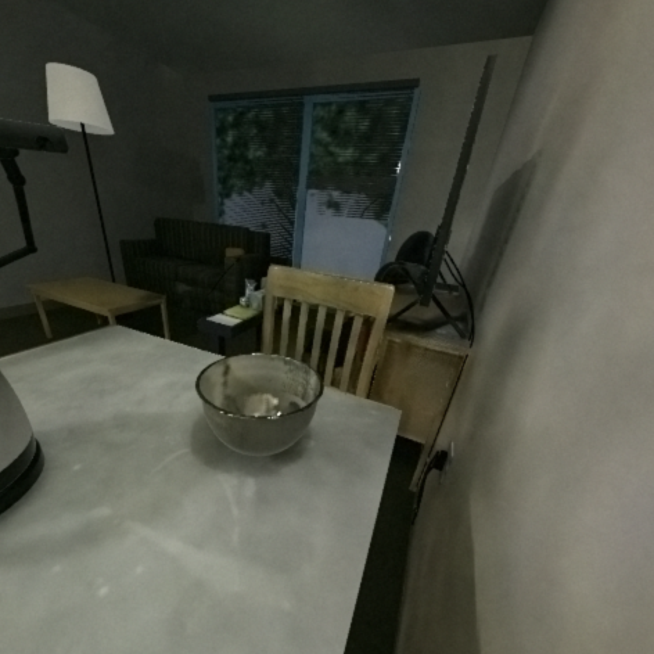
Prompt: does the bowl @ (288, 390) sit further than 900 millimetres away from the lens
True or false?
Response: false

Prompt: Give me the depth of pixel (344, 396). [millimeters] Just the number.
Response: 545

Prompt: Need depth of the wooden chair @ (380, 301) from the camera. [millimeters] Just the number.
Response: 908

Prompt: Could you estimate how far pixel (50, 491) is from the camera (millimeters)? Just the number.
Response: 271

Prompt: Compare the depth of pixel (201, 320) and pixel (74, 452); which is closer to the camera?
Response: pixel (74, 452)

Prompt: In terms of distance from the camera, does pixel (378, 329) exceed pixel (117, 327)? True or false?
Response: true

